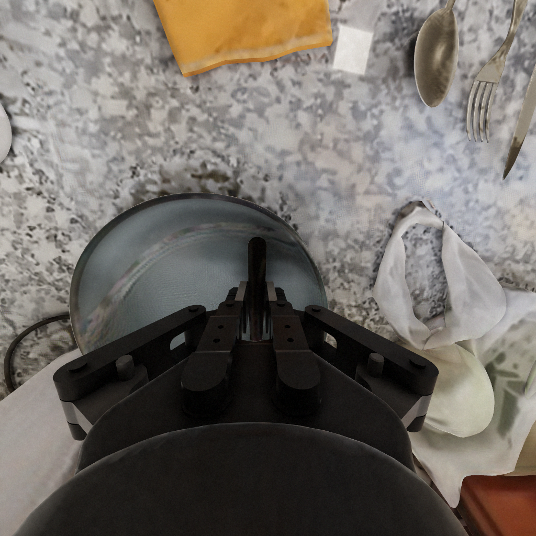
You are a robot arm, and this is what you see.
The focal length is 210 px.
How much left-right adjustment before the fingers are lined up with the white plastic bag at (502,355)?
For the white plastic bag: 0.24 m right.
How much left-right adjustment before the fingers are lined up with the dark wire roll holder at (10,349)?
For the dark wire roll holder: 0.22 m left.
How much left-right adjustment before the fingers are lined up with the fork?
For the fork: 0.18 m right.
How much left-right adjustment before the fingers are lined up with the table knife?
For the table knife: 0.22 m right.
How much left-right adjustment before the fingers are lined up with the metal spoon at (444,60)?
For the metal spoon at (444,60): 0.14 m right.
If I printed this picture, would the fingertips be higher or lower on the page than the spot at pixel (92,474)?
The fingertips are higher in the picture.
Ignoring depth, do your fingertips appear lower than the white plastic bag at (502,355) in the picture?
No.
